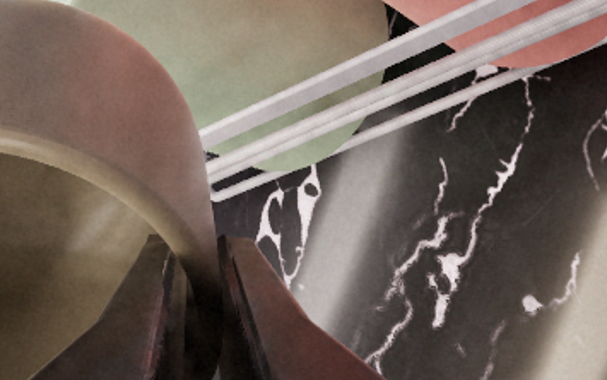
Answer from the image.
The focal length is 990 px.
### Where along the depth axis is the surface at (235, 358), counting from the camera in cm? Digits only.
11.9

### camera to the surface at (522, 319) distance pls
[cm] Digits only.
33.5

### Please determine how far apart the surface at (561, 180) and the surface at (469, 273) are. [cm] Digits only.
4.4

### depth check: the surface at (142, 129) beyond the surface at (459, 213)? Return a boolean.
False

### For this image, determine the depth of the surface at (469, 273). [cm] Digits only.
34.7

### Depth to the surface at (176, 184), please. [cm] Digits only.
12.9

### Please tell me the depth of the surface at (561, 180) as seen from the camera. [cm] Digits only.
33.2

